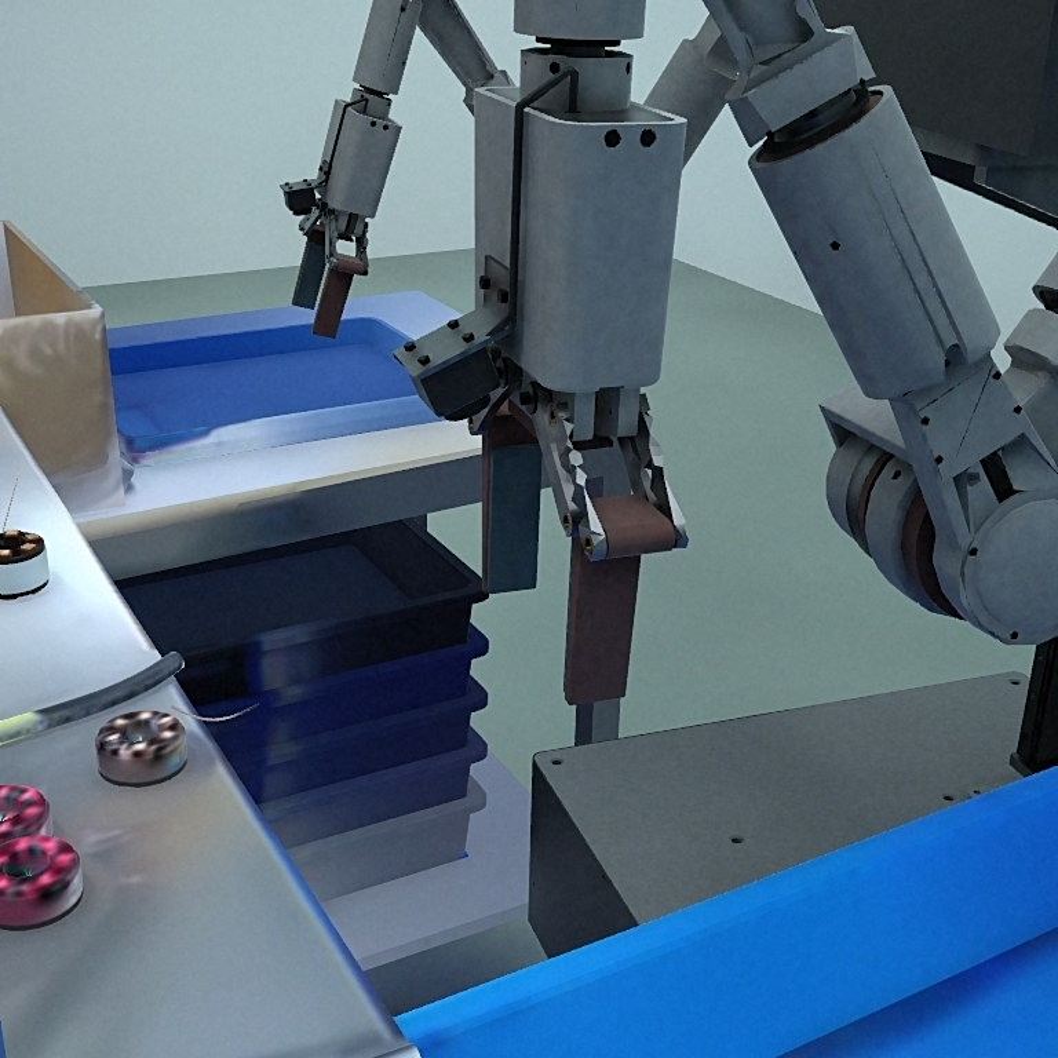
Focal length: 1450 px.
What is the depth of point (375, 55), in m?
1.201
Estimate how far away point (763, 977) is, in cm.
61.6
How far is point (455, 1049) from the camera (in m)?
0.540
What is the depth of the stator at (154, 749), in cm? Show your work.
Real size ≈ 3.5 cm
Opposite edges: (96, 749), (187, 749)
Apparent size = 187 - 96 = 91 px
Depth = focal length · real size / apparent size = 1450 · 3.5 / 91 = 55.8 cm
